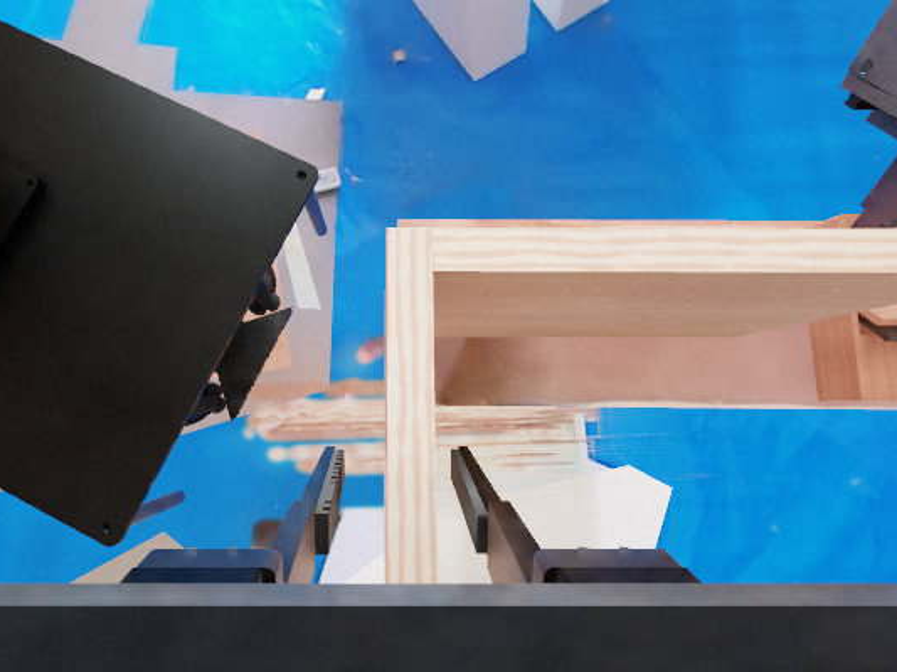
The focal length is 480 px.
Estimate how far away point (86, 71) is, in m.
0.621
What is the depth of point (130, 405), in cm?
55.7
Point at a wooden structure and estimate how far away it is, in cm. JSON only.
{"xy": [621, 371], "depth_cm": 29.7}
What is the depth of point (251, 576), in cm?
8.3
